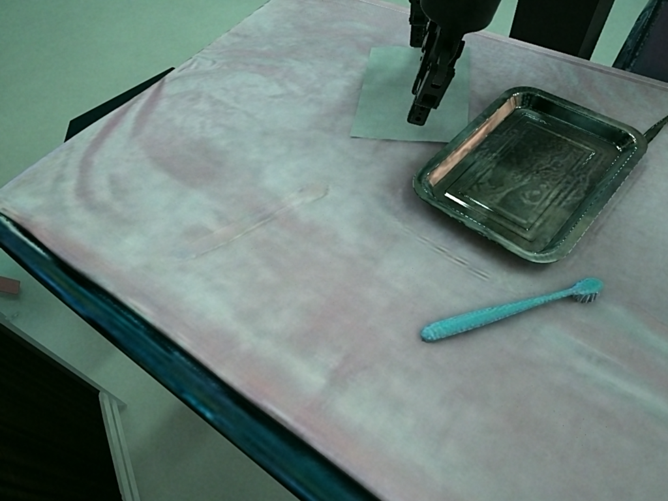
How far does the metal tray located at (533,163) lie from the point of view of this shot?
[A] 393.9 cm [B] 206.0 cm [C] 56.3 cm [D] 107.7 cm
[C] 56.3 cm
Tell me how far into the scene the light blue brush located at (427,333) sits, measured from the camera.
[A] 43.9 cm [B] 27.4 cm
[A] 43.9 cm
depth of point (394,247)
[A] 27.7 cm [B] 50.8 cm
[B] 50.8 cm
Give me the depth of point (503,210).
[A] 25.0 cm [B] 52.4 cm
[B] 52.4 cm
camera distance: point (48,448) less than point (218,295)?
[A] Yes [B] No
[B] No
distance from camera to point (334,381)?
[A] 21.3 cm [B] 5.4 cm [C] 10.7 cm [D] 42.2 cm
[D] 42.2 cm
